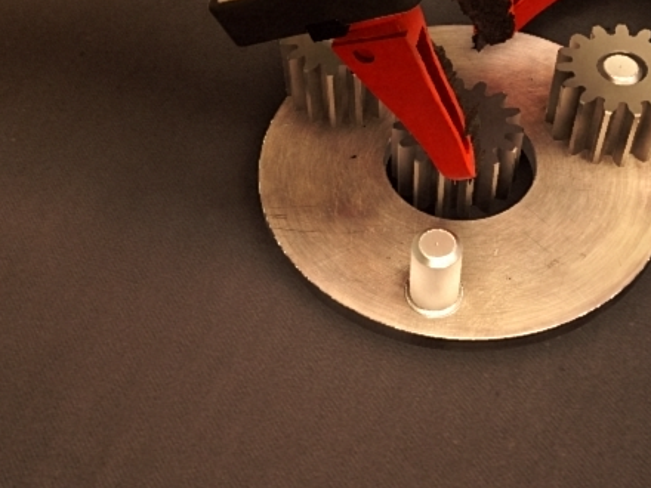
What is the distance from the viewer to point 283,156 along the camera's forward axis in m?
0.31

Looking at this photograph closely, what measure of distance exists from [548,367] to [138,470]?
122 mm

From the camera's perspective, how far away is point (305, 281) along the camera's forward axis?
0.931 ft

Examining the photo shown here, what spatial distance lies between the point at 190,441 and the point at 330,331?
0.175ft

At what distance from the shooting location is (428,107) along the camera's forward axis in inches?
9.13

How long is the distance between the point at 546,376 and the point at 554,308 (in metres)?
0.02

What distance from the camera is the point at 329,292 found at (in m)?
0.28

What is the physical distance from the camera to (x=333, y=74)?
296 millimetres

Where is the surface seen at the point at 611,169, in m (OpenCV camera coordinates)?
(0.095, -0.025, 0.298)

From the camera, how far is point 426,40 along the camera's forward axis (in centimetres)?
22.4

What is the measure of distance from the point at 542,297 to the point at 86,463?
0.14 meters

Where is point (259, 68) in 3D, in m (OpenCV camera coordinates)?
(-0.026, -0.069, 0.348)

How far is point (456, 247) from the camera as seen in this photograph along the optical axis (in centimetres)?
25.3

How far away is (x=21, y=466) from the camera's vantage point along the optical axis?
0.26 metres

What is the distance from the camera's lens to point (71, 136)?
1.092 feet

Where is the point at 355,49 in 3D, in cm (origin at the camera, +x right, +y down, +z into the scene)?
(0.7, -4.8, 21.8)

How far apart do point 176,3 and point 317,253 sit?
14.9 centimetres

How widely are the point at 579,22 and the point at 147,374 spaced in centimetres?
21.4

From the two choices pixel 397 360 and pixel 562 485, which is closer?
pixel 562 485
